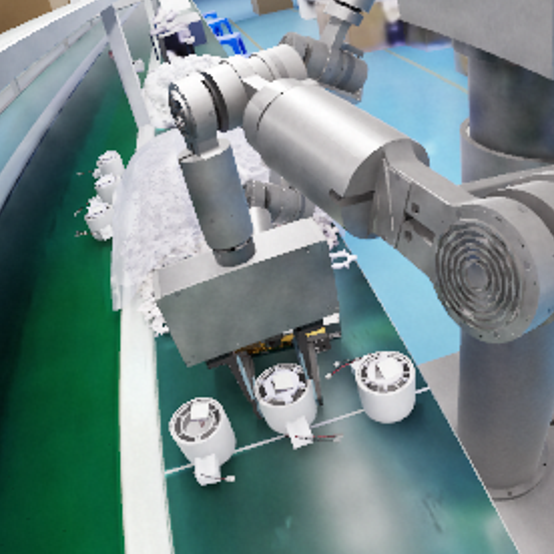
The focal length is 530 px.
Q: Depth to the white fan housing at (298, 420), please. Round it.
A: about 21 in
Q: What's the z-distance of the surface at (117, 462) from the camera? Round it.
A: about 23 in
Q: Which of these two is further from the camera: the surface at (530, 217), the surface at (257, 512)?
A: the surface at (257, 512)
